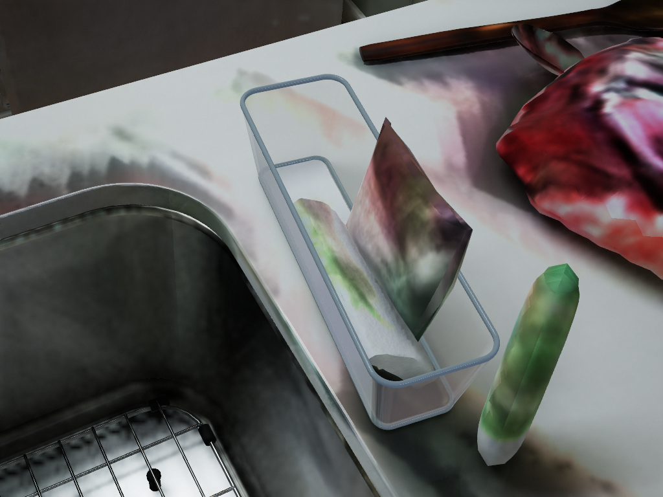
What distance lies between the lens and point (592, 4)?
0.807 meters

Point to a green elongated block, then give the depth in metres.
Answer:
[511, 384], 0.474 metres

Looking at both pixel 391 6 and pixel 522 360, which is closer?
pixel 522 360

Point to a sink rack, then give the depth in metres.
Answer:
(152,477), 0.743 metres

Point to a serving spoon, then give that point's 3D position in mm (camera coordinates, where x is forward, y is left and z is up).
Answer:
(550,49), at (746, -167, 152)

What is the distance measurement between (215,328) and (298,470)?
0.127m

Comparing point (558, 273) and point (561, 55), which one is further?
point (561, 55)

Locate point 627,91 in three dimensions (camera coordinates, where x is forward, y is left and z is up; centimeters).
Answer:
(64.6, -19.6, 10.4)

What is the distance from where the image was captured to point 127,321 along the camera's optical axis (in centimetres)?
74.1

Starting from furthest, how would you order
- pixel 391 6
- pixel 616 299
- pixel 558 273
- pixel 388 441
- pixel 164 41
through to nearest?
pixel 391 6, pixel 164 41, pixel 616 299, pixel 388 441, pixel 558 273

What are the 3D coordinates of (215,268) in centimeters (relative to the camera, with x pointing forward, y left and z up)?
(66.7, 7.9, -1.4)

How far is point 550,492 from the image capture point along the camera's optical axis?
20.39 inches

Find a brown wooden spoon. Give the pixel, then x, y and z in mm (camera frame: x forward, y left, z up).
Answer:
[628,15], at (782, -238, 187)

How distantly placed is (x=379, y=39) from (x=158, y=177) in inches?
8.69

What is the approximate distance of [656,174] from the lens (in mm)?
596

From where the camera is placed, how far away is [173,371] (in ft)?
2.600

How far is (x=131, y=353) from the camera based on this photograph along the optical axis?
2.529ft

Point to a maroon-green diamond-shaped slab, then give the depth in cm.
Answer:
(401, 227), 52.2 cm

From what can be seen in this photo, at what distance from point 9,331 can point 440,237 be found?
0.346 metres

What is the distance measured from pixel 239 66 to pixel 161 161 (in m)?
0.113

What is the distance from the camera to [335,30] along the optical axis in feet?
2.496

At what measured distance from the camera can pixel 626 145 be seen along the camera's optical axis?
0.611 meters
